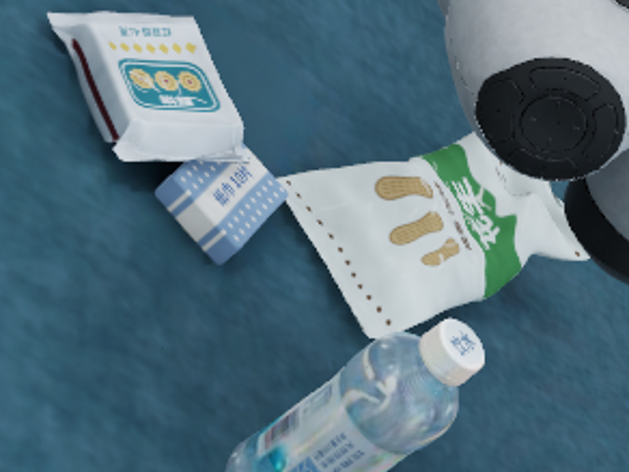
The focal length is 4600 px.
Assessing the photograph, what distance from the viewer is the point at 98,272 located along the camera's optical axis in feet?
7.878

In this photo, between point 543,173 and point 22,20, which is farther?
point 22,20

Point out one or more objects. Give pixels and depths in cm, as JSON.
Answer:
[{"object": "clear water bottle", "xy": [300, 464], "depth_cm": 232.8}, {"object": "small white snack packet", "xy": [179, 119], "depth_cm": 246.3}]

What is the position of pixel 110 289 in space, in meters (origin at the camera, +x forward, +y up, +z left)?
(2.400, -0.028, 0.106)

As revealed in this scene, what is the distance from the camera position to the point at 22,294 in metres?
2.349

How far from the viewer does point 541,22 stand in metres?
2.188

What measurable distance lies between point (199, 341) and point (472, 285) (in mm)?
204

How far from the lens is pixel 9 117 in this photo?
2.426 meters

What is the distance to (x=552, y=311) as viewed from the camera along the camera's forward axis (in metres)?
2.668

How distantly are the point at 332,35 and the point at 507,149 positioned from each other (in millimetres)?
490

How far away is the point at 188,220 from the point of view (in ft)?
8.097

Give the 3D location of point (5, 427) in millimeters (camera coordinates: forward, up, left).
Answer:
(2280, -95, 153)

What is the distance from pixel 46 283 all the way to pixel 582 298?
1.453 ft

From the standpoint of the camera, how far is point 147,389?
237.4cm

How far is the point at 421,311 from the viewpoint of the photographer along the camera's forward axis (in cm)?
253.7

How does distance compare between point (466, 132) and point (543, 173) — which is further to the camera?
point (466, 132)

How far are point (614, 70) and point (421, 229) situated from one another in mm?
384
